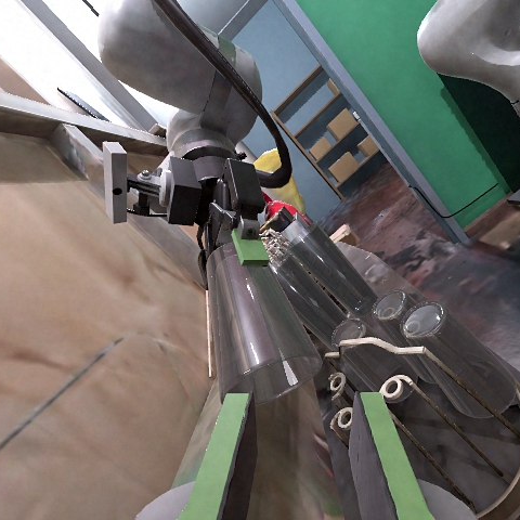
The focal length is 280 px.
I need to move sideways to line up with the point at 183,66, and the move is 13 cm to the left.
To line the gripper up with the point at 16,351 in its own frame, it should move 32 cm to the left and 9 cm down.
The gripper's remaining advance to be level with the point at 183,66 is 26 cm.
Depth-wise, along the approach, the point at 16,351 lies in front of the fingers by 20 cm.
